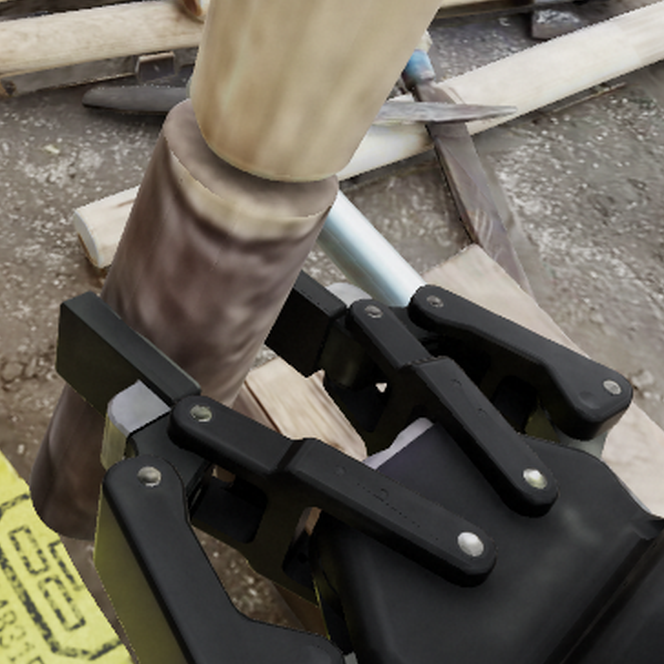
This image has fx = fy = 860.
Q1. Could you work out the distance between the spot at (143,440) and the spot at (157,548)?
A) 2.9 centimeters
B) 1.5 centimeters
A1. A

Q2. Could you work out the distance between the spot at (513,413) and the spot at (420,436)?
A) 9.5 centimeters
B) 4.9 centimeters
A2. B

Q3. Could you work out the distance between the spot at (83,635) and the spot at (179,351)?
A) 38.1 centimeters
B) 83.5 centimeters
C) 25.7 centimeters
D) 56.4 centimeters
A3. C

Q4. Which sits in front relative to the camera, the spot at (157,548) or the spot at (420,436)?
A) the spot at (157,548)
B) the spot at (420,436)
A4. A

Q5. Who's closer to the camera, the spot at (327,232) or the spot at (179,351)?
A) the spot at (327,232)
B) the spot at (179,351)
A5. B

